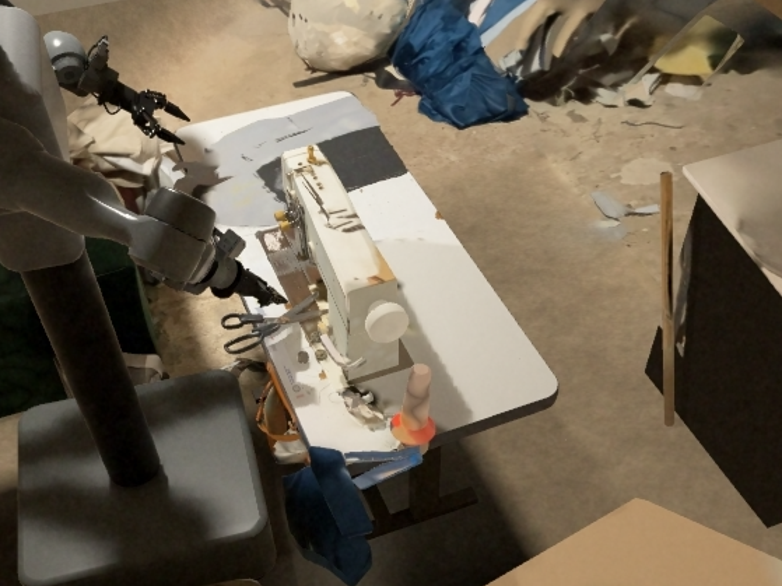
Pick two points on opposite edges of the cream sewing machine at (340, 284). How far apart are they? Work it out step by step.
True size ≈ 50.0 cm
Opposite edges: (281, 157), (384, 376)
Size in the image = √((384 − 281)² + (376 − 157)²) = 242 px
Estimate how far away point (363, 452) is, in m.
1.63
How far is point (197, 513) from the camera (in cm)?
217.0
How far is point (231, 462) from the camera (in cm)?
227.0
